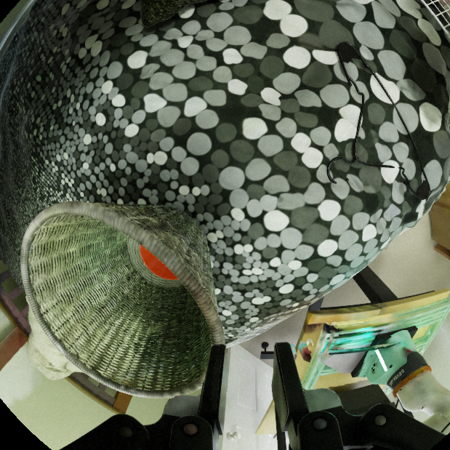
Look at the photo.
Query: Give the horizontal offset in the image from the fingertips to the wicker basket located at (198, 301).
Result: 40 mm to the left
Query: Compute the up-down displacement of the spot at pixel (168, 118) from the gripper's pointing axis in the gripper frame.
Result: 201 mm up
Query: Distance between end-effector fingertips and the spot at pixel (51, 320)?
Result: 310 mm
Query: The spot at pixel (168, 118), relative to the gripper: left side or right side?
Result: Left
Query: aligned with the spot at pixel (282, 233) within 40 mm? (Y/N)
Result: N
